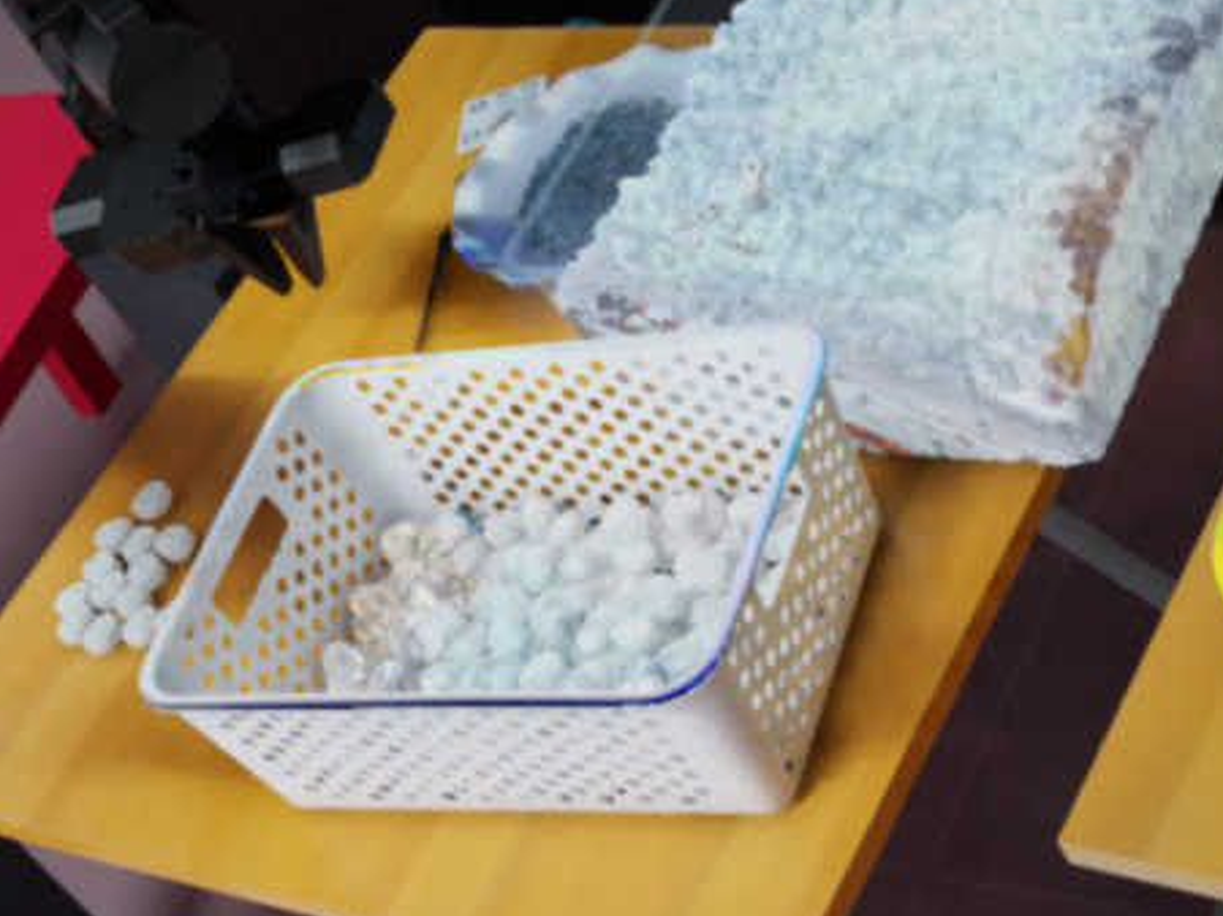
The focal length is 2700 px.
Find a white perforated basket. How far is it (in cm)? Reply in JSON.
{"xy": [724, 732], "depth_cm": 111.4}
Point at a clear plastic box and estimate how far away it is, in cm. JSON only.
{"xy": [1020, 384], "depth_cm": 119.1}
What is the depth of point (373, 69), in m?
2.428
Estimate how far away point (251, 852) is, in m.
1.288
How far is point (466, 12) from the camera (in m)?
2.298
